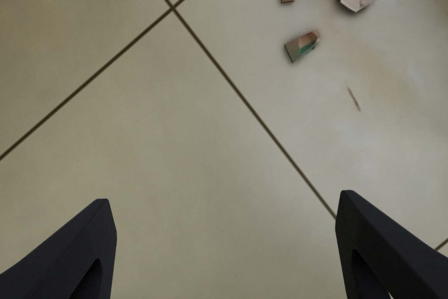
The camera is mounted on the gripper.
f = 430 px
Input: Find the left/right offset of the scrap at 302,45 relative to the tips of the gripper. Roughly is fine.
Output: Right 9 cm.
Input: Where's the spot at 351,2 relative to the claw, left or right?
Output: Right.
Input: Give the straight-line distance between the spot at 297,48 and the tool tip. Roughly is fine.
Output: 38 cm.
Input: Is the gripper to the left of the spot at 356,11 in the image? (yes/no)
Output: Yes.
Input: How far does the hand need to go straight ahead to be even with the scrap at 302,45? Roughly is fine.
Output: 36 cm.
